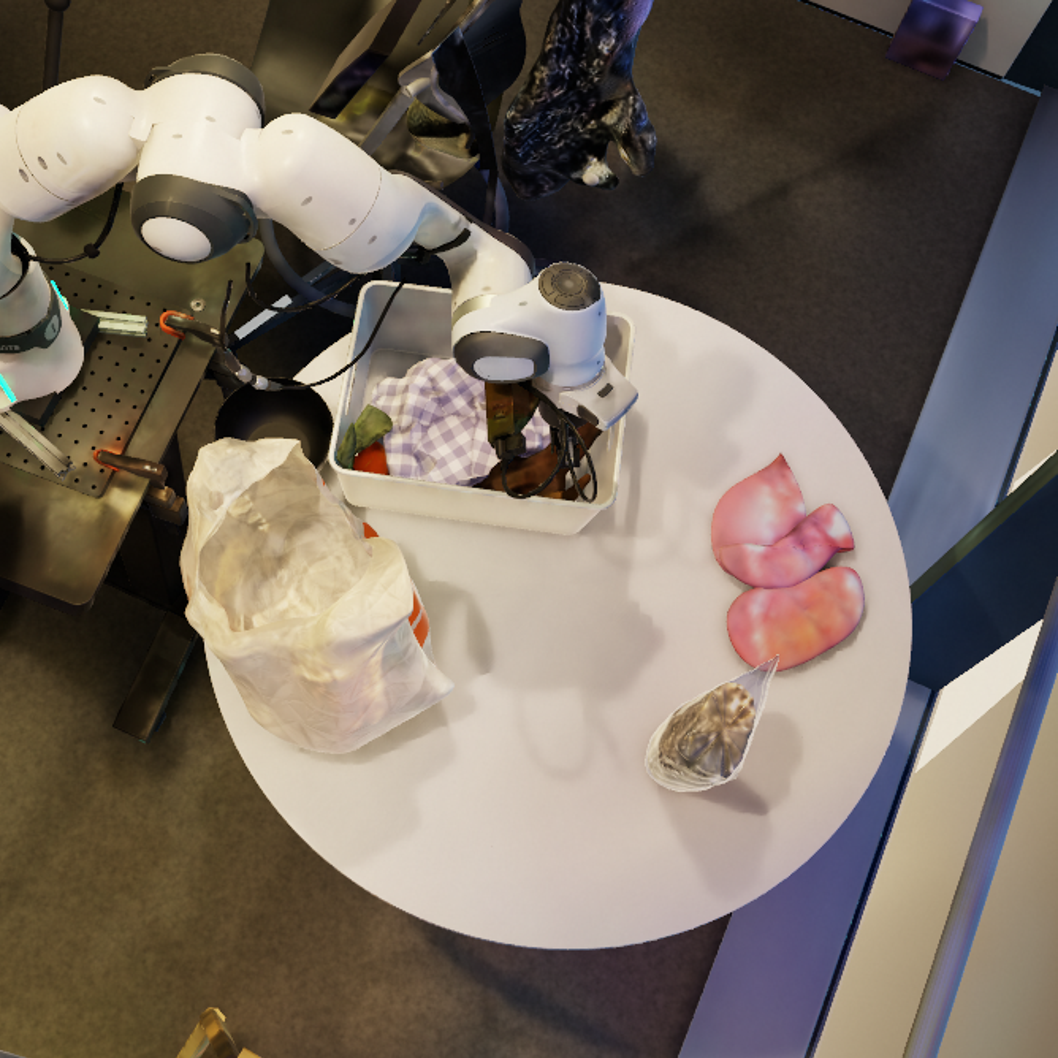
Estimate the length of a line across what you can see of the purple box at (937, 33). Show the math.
Real span ≈ 15.1 cm
Endpoints: (903, 16), (962, 46)
Span in pixels = √((962 − 903)² + (46 − 16)²) = 66 px
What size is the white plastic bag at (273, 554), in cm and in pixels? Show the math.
Real span ≈ 42.4 cm
Endpoints: (202, 446), (389, 729)
Span in pixels = √((389 − 202)² + (729 − 446)²) = 339 px
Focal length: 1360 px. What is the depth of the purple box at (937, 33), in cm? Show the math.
Depth = focal length × real span / span in pixels = 1360 × 15.1 / 66 = 311.2 cm
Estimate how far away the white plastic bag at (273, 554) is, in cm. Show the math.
Depth = focal length × real span / span in pixels = 1360 × 42.4 / 339 = 170.1 cm
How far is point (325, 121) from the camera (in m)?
2.24
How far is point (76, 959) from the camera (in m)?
2.42
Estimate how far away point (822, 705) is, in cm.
186.8
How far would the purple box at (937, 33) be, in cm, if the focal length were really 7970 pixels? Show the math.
Depth = focal length × real span / span in pixels = 7970 × 15.1 / 66 = 1823.4 cm
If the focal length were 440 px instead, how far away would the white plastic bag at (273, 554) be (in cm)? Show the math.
Depth = focal length × real span / span in pixels = 440 × 42.4 / 339 = 55.0 cm
